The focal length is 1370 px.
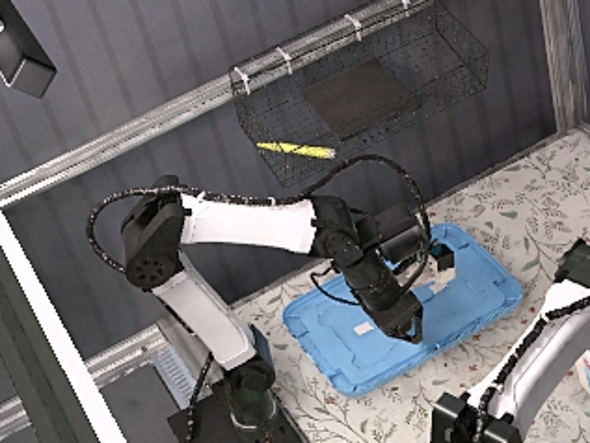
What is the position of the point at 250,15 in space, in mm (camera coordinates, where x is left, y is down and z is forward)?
(67, -310, 2064)

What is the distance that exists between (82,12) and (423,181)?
0.734m

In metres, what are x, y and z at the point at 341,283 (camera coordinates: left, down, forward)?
(-0.076, 0.102, 2.245)

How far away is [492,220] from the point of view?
7.469 feet

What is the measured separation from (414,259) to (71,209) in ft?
1.755

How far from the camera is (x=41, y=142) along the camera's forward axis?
201.0cm

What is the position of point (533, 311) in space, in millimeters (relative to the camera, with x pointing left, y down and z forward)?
(-365, 138, 2098)

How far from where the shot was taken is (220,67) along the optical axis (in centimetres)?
208.9

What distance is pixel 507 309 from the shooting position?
2.090 meters

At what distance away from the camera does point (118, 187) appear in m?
2.114

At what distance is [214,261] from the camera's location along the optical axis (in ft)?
7.492

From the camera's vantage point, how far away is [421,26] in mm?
2217

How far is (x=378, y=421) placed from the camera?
2.007m

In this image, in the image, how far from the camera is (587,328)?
141.0cm

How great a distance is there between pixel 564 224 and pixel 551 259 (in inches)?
3.30
